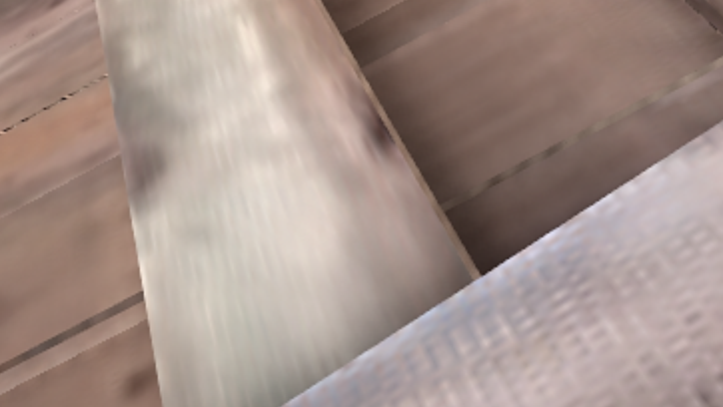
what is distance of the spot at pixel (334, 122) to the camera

14.7 cm

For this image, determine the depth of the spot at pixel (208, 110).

16.7 cm

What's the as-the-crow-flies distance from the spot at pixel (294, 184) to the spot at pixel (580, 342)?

7.5 cm

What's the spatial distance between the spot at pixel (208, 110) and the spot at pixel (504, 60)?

7.3 cm

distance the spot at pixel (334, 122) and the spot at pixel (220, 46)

4.9 cm

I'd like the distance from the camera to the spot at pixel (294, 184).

14.3 cm

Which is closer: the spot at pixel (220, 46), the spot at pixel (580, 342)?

the spot at pixel (580, 342)

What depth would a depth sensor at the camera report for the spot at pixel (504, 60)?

16.8 cm

